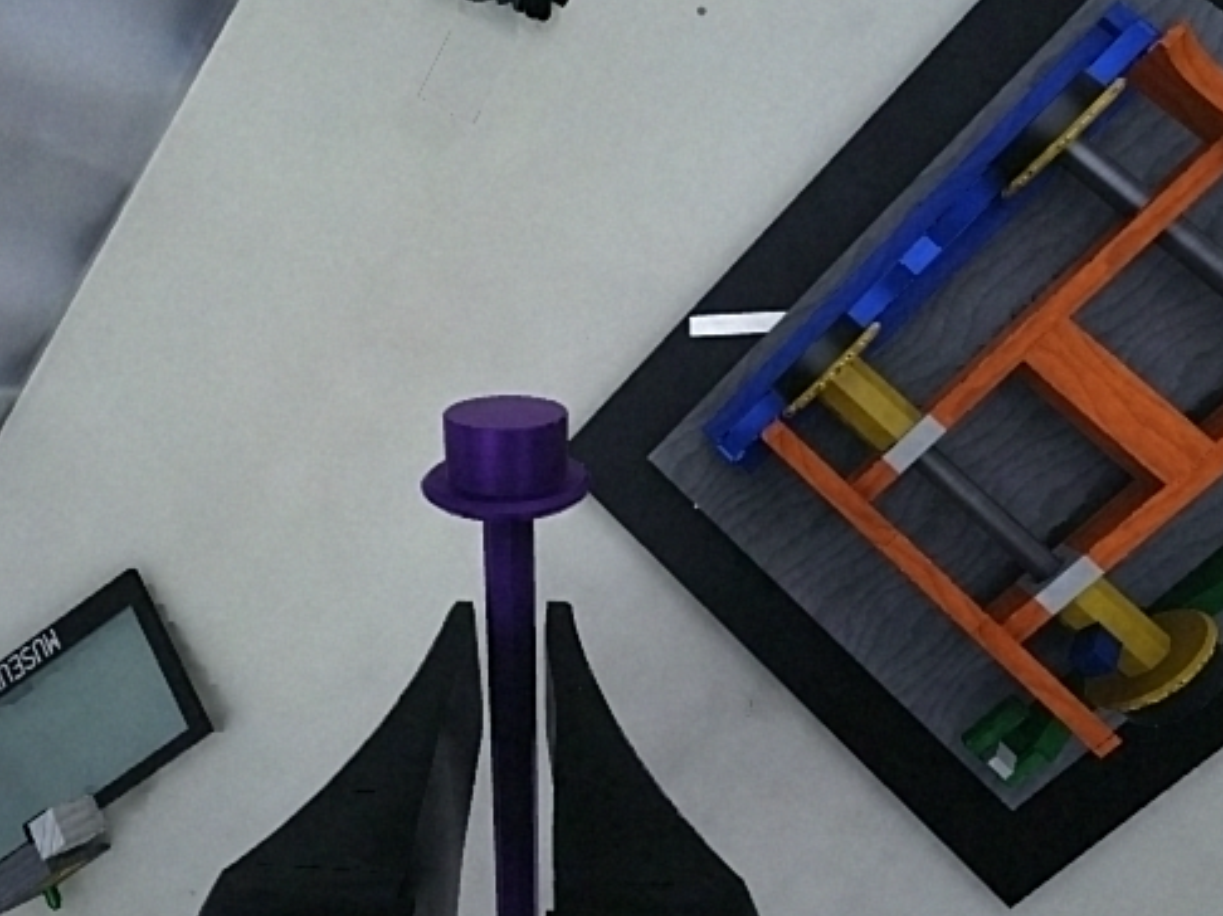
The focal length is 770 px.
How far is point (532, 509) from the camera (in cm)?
11.3
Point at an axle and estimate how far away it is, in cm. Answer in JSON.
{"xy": [829, 363], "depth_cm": 24.8}
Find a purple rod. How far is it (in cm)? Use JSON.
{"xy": [507, 484], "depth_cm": 11.5}
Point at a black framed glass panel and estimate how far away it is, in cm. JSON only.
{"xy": [23, 718], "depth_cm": 38.7}
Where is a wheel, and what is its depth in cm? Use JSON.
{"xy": [1191, 660], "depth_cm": 22.7}
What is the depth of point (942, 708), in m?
0.291
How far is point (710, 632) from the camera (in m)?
0.325
